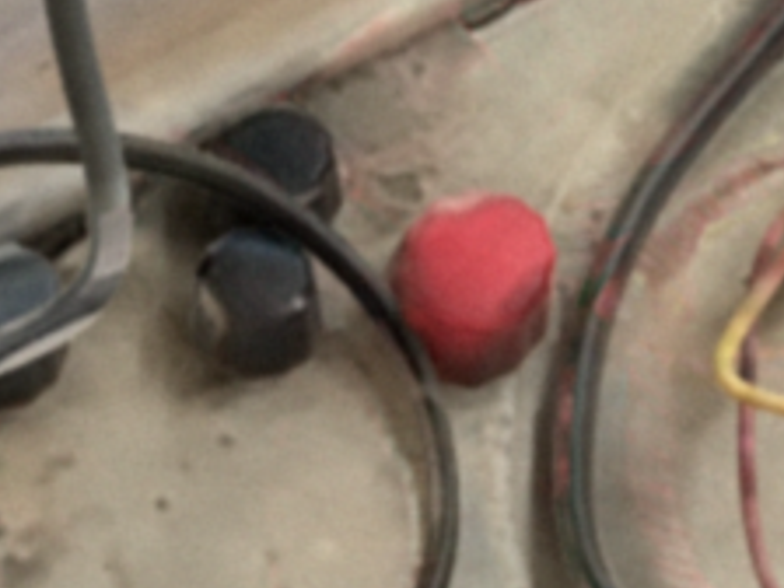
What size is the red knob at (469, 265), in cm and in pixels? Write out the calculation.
Physical size ~ 3.2 cm
Endpoints: (447, 196), (507, 377)
Size in the image = sqrt((507 - 447)**2 + (377 - 196)**2) = 191 px
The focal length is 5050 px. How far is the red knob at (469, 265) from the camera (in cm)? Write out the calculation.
Depth = focal length * physical size / size in the image = 5050 * 3.2 / 191 = 84.6 cm
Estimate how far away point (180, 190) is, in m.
0.837
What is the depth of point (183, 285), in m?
0.831
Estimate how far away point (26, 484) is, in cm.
81.7
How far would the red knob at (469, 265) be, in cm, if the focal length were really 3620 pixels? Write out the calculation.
Depth = focal length * physical size / size in the image = 3620 * 3.2 / 191 = 60.6 cm
